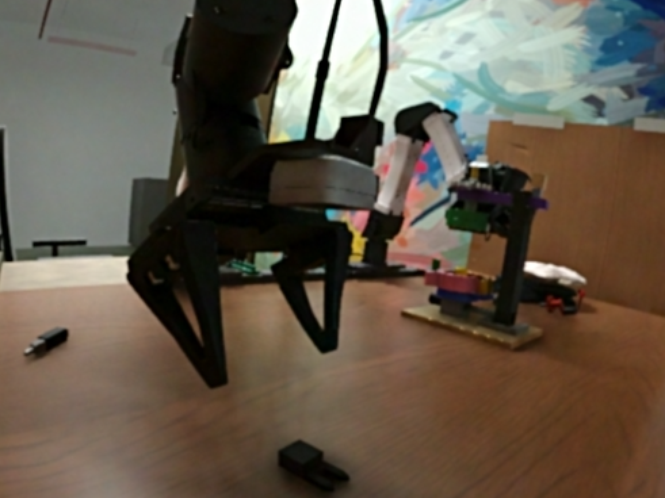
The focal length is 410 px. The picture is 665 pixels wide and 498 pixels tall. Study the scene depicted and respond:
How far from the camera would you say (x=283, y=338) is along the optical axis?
0.480 meters

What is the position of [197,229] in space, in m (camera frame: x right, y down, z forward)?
(-0.063, -0.010, 0.184)

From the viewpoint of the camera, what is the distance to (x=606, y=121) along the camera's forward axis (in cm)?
112.2

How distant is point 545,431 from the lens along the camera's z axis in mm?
283

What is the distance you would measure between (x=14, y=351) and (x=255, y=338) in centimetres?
28.0

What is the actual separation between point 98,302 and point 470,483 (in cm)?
55.0

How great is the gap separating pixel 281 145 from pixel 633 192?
1.294 metres

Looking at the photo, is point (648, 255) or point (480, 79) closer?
point (648, 255)

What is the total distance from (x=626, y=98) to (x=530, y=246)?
25.28 inches

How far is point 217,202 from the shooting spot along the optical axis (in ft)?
0.685

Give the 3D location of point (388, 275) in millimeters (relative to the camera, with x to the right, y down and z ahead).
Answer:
(145, 69, 1061)

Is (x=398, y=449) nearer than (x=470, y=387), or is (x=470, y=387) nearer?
(x=398, y=449)

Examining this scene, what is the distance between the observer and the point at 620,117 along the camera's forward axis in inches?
42.57

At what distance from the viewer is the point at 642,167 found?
40.21 inches

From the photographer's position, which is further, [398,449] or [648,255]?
[648,255]

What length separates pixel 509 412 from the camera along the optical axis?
320 mm

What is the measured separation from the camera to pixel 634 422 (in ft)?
0.945
